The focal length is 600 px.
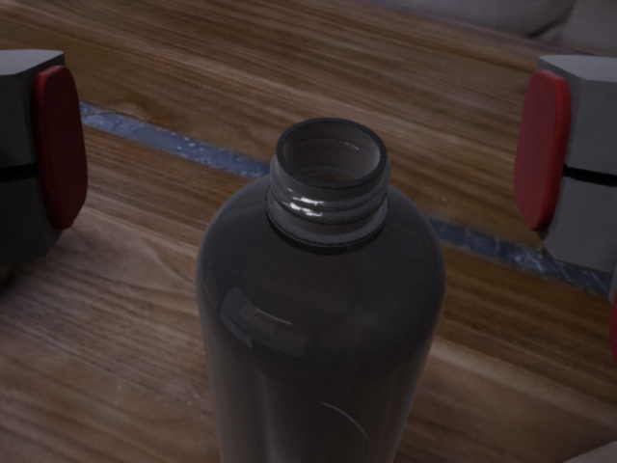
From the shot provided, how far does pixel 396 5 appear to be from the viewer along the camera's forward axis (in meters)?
0.55

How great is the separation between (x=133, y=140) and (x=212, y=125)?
0.177 feet

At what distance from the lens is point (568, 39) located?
0.52 metres

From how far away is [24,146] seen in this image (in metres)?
0.11

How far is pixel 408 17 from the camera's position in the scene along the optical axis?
21.12 inches

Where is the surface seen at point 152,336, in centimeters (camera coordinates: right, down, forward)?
(-7.7, 5.1, 29.3)

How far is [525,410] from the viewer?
0.898 feet

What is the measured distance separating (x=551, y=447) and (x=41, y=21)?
49.3 centimetres

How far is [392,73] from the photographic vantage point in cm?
47.0

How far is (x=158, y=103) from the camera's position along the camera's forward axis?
16.89 inches

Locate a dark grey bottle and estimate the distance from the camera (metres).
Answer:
[314,385], 0.139 metres

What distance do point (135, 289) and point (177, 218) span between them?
0.181 ft

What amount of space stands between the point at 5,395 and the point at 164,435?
7.6cm

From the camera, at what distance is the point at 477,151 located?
0.41 m

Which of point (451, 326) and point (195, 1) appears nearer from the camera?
point (451, 326)

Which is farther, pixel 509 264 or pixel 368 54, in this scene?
pixel 368 54

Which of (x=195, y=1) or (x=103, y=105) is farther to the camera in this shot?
(x=195, y=1)

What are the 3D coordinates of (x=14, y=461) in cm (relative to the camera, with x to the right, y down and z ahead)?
(-12.2, 9.6, 24.8)
